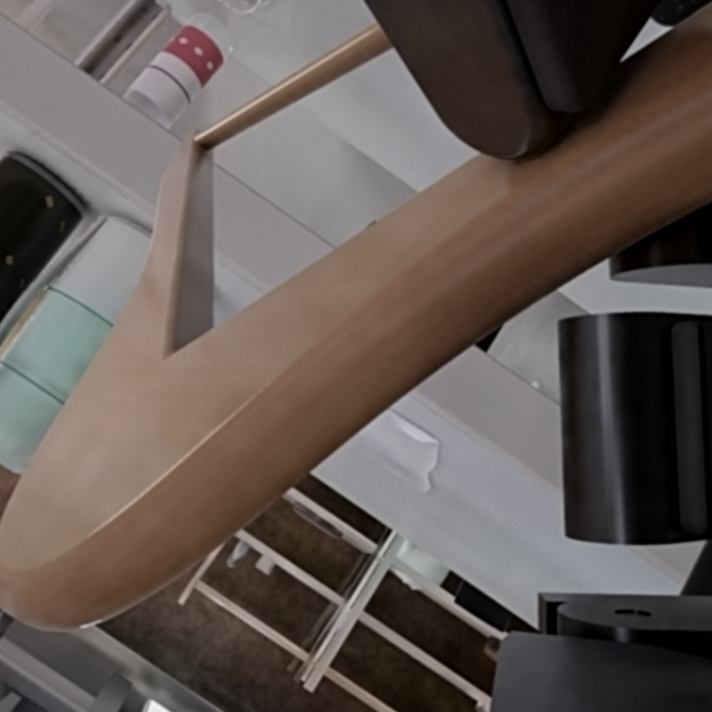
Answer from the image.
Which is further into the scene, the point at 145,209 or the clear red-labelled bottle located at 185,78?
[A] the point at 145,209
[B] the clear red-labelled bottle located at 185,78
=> B
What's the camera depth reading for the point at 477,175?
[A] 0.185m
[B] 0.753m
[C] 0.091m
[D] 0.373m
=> C
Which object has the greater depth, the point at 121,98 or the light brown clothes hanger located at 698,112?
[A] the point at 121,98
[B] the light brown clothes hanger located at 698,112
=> A
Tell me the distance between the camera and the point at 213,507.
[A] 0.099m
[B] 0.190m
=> A
